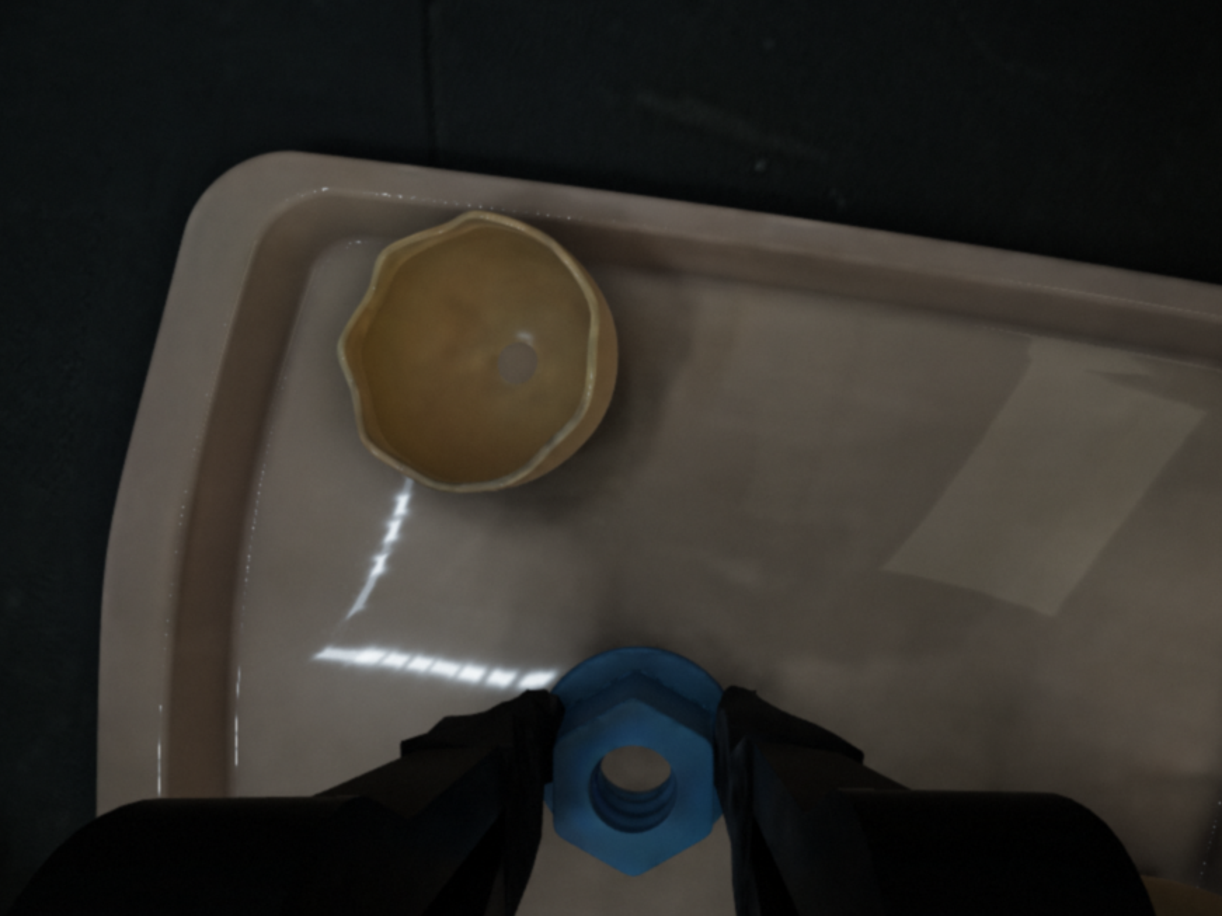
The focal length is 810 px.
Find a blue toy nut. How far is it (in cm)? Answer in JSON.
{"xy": [633, 683], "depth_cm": 12.6}
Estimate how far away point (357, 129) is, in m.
0.153
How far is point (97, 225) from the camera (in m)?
0.153
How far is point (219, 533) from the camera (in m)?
0.147
